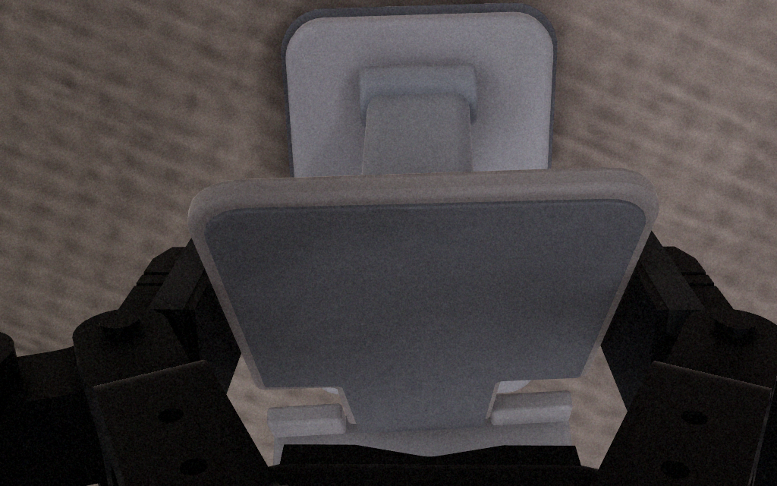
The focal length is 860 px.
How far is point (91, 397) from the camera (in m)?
0.097
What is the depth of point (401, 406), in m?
0.173
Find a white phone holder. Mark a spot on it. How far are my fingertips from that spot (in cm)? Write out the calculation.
Where the fingertips would meet: pixel (420, 271), depth ≈ 15.6 cm
White phone holder: pixel (379, 269), depth ≈ 12.4 cm
Forward = object depth − fingertip depth = 12.4 − 15.6 = -3.2 cm
Right of the fingertips ≈ -0.7 cm
Down from the fingertips ≈ -0.1 cm
Straight-line distance = √(forward² + right² + down²) = √((-3.2)² + (-0.7)² + (-0.1)²) = 3.3 cm
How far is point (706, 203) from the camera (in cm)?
25.3
